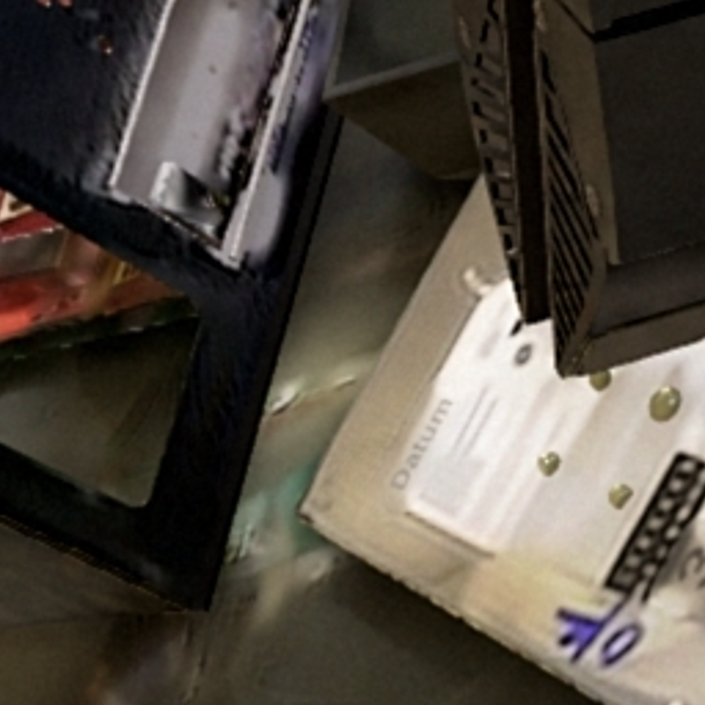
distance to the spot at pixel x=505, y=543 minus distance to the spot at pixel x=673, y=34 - 4 inches
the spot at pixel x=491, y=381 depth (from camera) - 15 inches
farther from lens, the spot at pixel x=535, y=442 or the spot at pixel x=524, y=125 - the spot at pixel x=535, y=442
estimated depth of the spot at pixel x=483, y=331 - 16 inches
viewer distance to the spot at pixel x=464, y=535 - 15 inches
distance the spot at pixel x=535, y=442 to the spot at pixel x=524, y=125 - 3 inches
